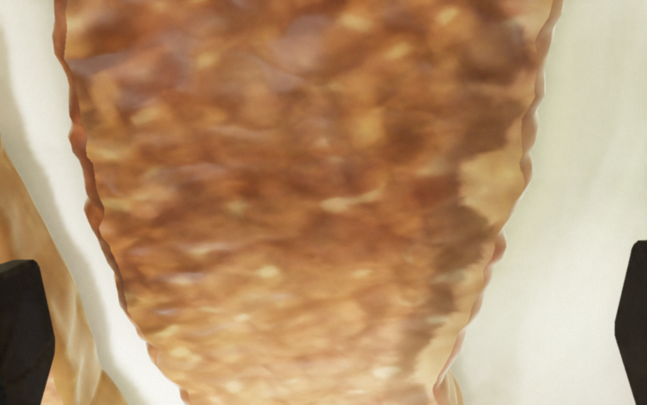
Question: Need depth of the surface at (138, 152) from the camera. No need to be exact. Write numbers in words.
Answer: Nine centimetres

Question: Where along the depth axis is the surface at (254, 224), counting from the camera? No need to be exact. Write numbers in words.
Answer: Ten centimetres

Question: From where this photo was taken, how far away is the surface at (360, 76)? No need to be exact. Write numbers in words.
Answer: Nine centimetres

